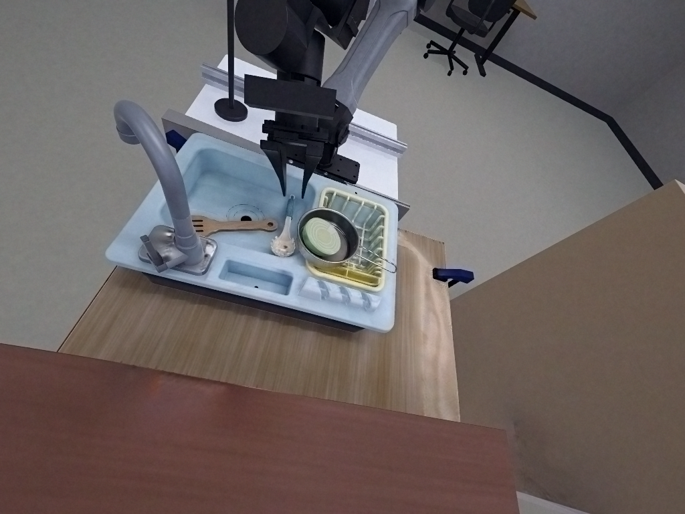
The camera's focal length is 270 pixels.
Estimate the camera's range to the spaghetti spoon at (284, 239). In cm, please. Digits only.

44.4

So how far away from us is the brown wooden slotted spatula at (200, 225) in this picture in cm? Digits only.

43.9

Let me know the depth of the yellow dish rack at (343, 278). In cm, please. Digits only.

41.8

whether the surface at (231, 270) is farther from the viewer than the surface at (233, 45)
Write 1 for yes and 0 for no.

0

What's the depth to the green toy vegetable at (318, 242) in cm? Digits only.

38.6

